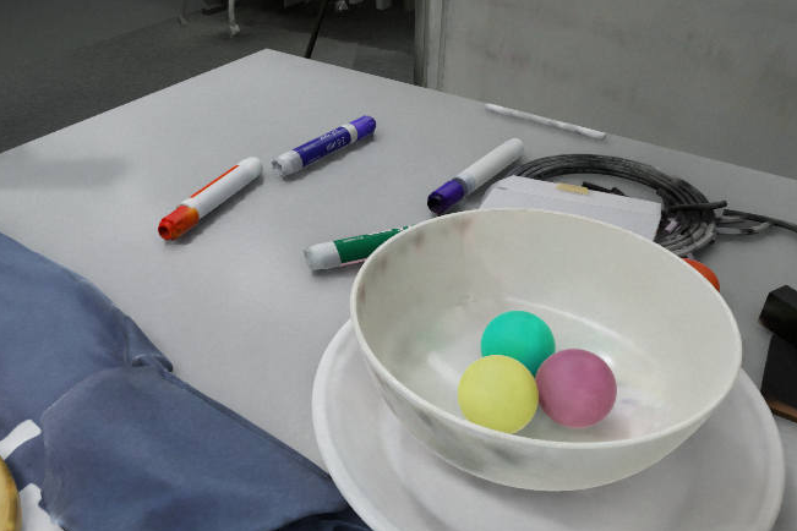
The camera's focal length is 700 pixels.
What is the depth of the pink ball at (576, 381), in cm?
33.2
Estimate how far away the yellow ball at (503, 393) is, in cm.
32.8
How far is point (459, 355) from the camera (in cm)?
39.4
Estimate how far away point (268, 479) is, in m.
0.319
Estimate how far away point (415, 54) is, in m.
1.375
